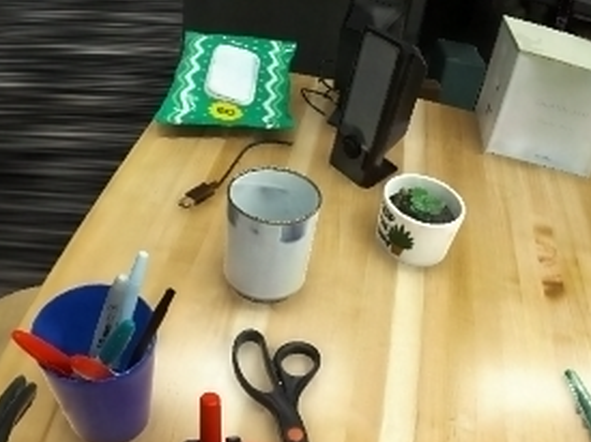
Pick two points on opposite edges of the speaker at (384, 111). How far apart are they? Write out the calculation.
True span ≈ 7.3 cm
Opposite edges: (344, 100), (410, 118)
Apparent span = sqrt((410 - 344)^2 + (118 - 100)^2) = 68 px
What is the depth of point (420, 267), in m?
0.580
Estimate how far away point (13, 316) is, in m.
0.904
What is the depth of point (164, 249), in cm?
56.6
